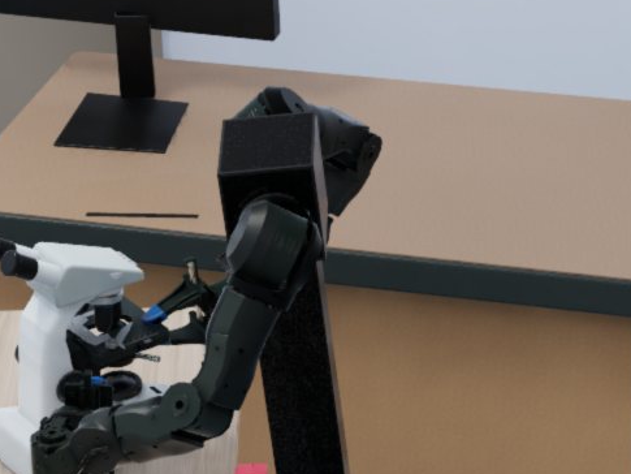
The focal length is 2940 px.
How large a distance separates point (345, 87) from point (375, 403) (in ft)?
2.076

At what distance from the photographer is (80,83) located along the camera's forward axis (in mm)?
5130

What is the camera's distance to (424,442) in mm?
4723

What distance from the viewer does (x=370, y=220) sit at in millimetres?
4625

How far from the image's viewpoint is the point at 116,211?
4688 millimetres

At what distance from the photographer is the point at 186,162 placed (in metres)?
4.837

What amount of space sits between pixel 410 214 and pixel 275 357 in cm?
88.3

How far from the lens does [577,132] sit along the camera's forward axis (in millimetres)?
4879

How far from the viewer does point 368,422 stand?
473.7 cm

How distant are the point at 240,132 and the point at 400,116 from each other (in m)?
1.251

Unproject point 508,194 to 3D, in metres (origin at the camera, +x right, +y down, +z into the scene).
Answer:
(0.306, -0.067, 4.687)

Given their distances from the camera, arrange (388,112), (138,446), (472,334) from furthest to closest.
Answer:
(388,112), (472,334), (138,446)

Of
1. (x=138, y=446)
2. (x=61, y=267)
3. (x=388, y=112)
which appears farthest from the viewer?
(x=388, y=112)

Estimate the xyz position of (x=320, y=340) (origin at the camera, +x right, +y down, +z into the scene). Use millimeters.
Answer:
(7, 133, 3788)

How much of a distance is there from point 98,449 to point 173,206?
111.2 centimetres

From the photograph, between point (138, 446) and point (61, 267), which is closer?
point (138, 446)

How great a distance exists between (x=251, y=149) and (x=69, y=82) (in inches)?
58.97

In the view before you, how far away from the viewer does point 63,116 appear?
16.448 feet

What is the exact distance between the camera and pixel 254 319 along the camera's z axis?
11.713ft

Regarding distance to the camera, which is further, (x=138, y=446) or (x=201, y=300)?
(x=201, y=300)

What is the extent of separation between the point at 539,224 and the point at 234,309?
1115mm

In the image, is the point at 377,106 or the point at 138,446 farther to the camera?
the point at 377,106

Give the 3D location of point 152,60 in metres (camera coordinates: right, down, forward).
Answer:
(-0.278, -0.301, 5.027)
